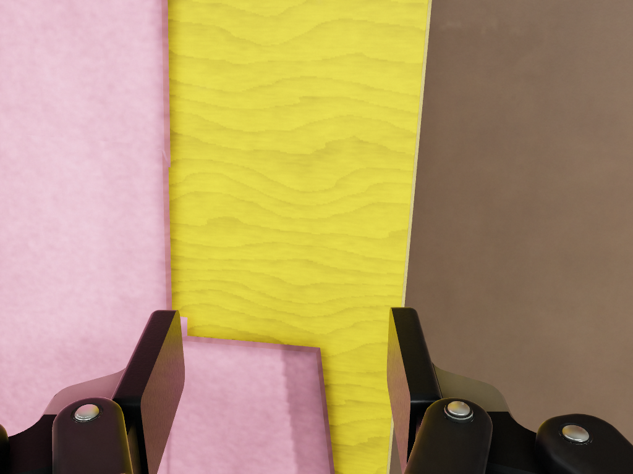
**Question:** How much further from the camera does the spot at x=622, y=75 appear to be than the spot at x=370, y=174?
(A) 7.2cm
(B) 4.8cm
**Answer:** A

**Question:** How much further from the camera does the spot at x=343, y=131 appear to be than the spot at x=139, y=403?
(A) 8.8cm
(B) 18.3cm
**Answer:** A

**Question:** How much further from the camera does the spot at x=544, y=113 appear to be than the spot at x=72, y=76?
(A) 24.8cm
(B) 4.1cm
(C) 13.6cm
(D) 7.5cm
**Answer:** D

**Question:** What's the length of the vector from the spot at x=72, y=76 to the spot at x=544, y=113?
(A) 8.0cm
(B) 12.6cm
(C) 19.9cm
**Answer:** C

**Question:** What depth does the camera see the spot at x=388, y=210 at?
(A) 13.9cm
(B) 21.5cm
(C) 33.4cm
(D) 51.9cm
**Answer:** B

